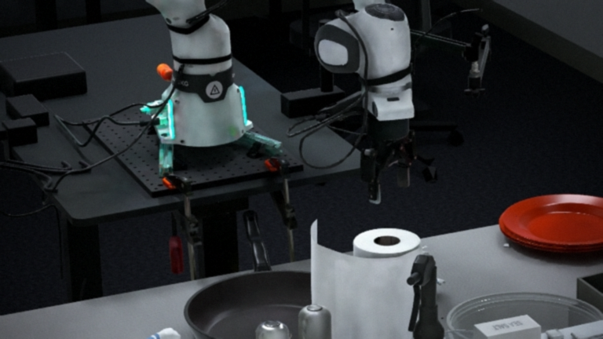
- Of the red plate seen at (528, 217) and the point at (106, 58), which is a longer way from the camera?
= point at (106, 58)
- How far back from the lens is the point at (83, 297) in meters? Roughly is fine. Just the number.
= 4.9
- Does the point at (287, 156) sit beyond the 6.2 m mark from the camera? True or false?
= false
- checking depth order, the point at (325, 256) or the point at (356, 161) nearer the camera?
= point at (325, 256)
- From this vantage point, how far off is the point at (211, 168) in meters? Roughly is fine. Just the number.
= 3.9
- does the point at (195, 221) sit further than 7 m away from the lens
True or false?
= false
